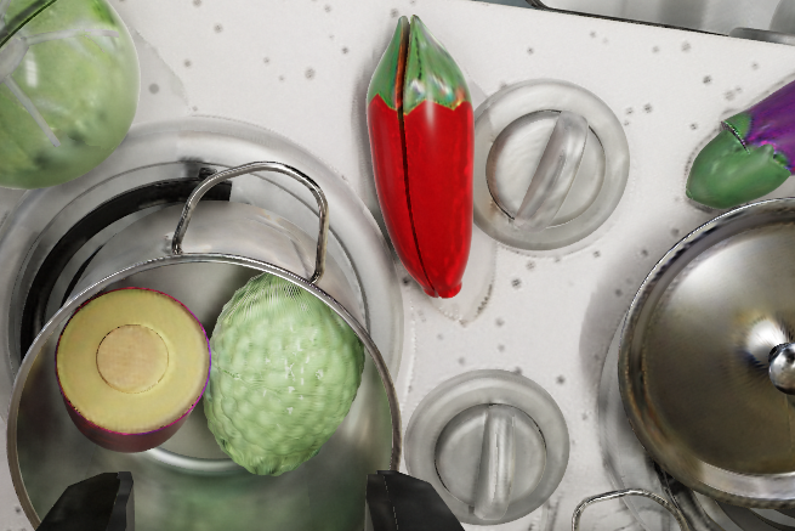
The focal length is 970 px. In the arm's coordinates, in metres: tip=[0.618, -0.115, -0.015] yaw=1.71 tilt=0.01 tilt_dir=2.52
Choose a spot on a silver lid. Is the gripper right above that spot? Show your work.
Silver lid: at (774, 333)
Where the gripper would land: (249, 394)
Error right in the picture ≈ 0.155 m
Error up in the picture ≈ 0.001 m
Picture right, in the arm's axes = (cos(yaw), sin(yaw)) = (cos(1.71), sin(1.71)) = (-0.139, 0.990)
Picture up, in the arm's axes = (-sin(yaw), cos(yaw)) = (-0.990, -0.139)
Move = error right × picture right + error up × picture up = 0.155 × (-0.139, 0.990) + 0.001 × (-0.990, -0.139) = (-0.023, 0.153) m
Target = tip + move = (0.618, -0.115) + (-0.023, 0.153) = (0.595, 0.038) m
Distance to move = √((-0.023)² + 0.153²) = 0.155 m
Lined up (within 0.02 m)? 0.155 ≥ 0.02, so no
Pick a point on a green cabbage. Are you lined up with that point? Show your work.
Green cabbage: at (46, 84)
Where the gripper would land: (249, 394)
Error right in the picture ≈ -0.049 m
Error up in the picture ≈ 0.078 m
Picture right, in the arm's axes = (cos(yaw), sin(yaw)) = (cos(1.71), sin(1.71)) = (-0.139, 0.990)
Picture up, in the arm's axes = (-sin(yaw), cos(yaw)) = (-0.990, -0.139)
Move = error right × picture right + error up × picture up = -0.049 × (-0.139, 0.990) + 0.078 × (-0.990, -0.139) = (-0.070, -0.059) m
Target = tip + move = (0.618, -0.115) + (-0.070, -0.059) = (0.548, -0.174) m
Distance to move = √((-0.070)² + (-0.059)²) = 0.092 m
Lined up (within 0.02 m)? 0.092 ≥ 0.02, so no
